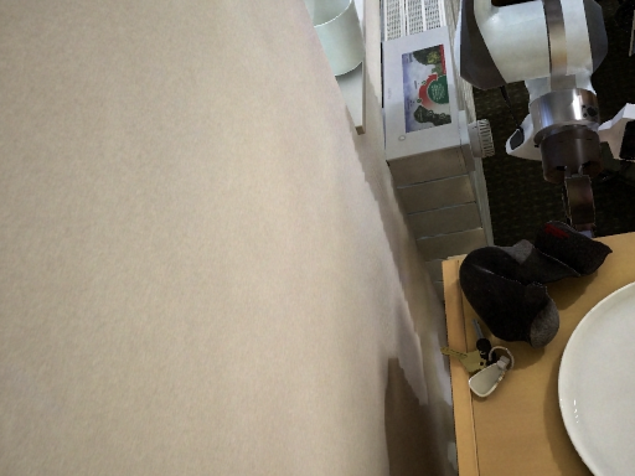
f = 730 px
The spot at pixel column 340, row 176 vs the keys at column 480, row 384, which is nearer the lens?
keys at column 480, row 384
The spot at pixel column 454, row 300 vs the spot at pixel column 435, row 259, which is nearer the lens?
spot at pixel column 454, row 300
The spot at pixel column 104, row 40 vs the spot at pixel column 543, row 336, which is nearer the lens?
spot at pixel column 104, row 40
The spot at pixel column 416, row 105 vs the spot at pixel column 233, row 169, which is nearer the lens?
spot at pixel column 233, row 169
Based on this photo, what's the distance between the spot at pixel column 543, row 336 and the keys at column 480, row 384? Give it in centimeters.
8.0
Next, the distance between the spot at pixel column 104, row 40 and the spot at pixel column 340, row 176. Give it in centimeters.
48.1
